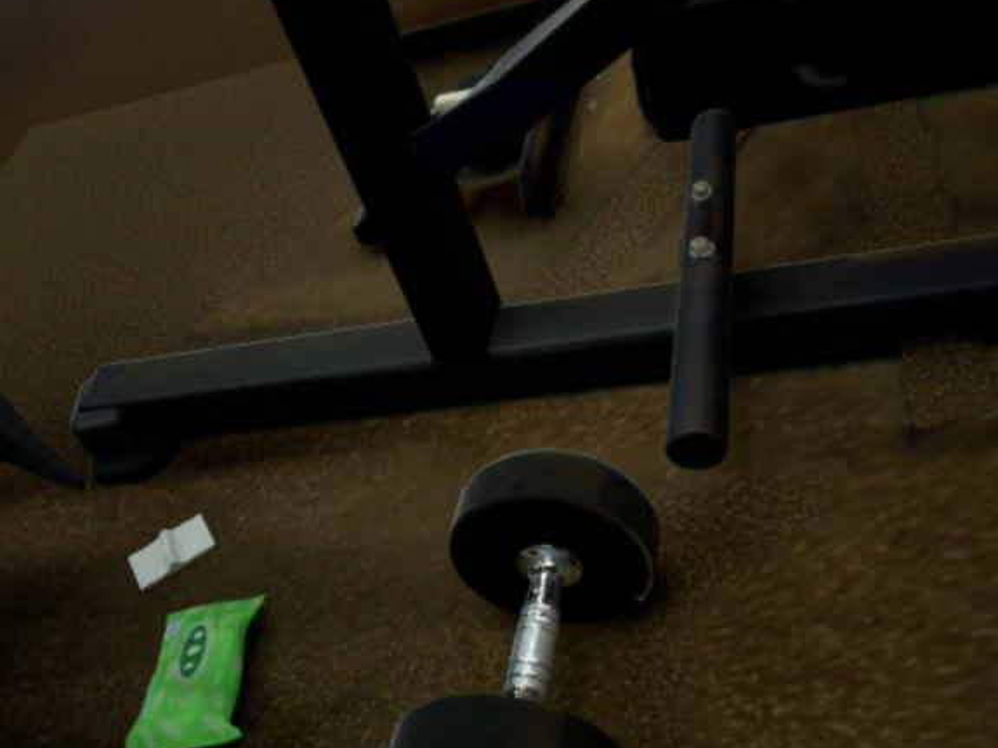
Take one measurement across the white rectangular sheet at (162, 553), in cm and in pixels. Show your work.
True size ≈ 7.7 cm
Edges: (133, 572), (206, 527)
Size in pixels = √((206 − 133)² + (572 − 527)²) = 86 px
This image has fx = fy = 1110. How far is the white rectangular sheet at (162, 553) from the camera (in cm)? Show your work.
Depth = focal length × true size ÷ size in pixels = 1110 × 7.7 ÷ 86 = 99.4 cm
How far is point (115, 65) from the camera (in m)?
2.016
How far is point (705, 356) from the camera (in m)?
0.812
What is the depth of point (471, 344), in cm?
100.1
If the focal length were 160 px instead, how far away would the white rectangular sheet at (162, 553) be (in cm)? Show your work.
Depth = focal length × true size ÷ size in pixels = 160 × 7.7 ÷ 86 = 14.3 cm
